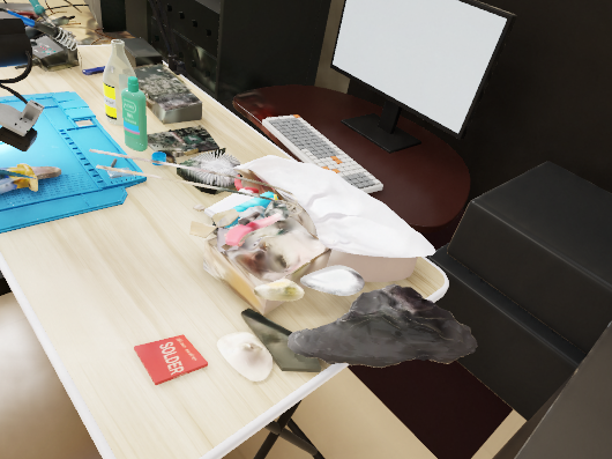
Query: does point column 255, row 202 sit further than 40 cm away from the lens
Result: yes
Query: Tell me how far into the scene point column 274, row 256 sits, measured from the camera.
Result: 68.0 cm
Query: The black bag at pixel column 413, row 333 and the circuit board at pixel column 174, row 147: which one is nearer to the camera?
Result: the black bag
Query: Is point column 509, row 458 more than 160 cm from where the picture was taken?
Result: no
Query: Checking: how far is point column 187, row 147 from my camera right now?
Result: 95.7 cm
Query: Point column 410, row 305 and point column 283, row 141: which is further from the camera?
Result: point column 283, row 141
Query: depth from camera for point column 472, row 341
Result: 65.1 cm
